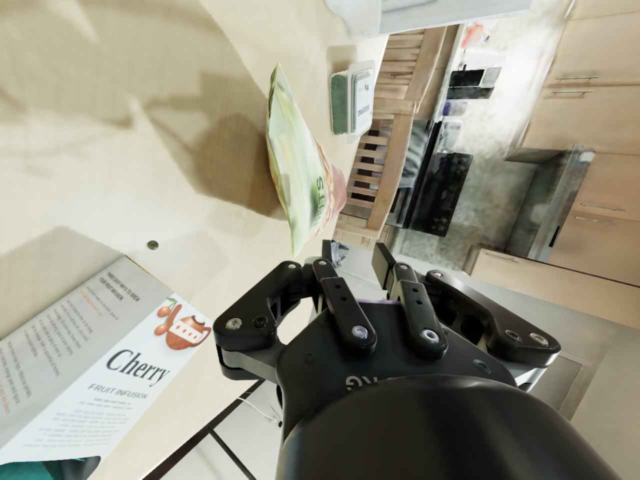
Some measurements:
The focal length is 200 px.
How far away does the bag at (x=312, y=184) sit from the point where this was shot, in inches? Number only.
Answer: 8.9
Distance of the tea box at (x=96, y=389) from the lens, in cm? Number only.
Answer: 12.7
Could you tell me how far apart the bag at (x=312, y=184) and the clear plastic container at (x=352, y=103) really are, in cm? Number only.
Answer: 26.9
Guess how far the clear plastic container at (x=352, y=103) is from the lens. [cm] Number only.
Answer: 38.9
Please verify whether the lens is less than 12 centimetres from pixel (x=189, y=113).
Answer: No.
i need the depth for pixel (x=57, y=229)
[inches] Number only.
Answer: 6.0
